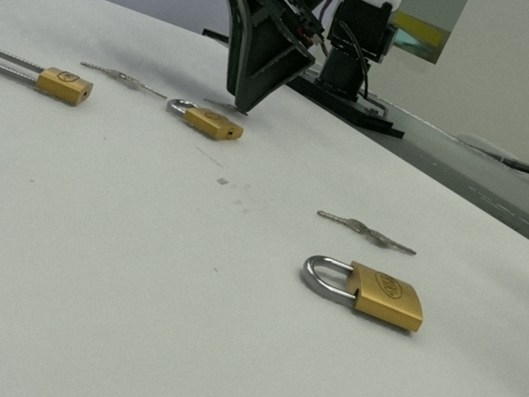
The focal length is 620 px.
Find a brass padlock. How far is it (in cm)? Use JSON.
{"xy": [403, 298], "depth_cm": 28.5}
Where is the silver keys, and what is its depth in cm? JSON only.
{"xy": [356, 227], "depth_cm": 39.1}
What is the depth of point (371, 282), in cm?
28.5
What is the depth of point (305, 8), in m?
0.522
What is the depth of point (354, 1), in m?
0.828
